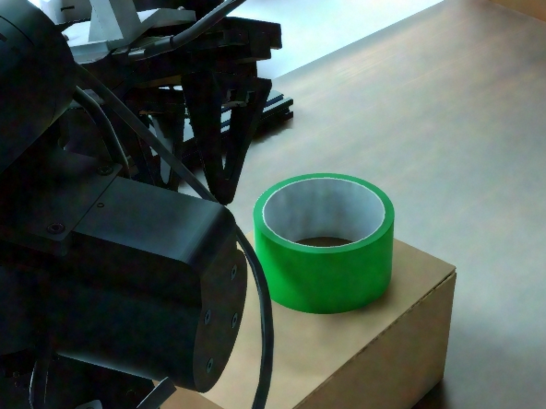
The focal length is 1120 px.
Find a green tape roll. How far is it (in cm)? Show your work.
Pixel: (284, 271)
Opposite edges: (254, 243), (392, 243)
Apparent size = 392 - 254 = 138 px
Real size ≈ 8.7 cm
Depth = focal length × real size / apparent size = 1120 × 8.7 / 138 = 70.6 cm
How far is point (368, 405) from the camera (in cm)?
72.4
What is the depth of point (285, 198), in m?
0.742
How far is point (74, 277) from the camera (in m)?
0.408
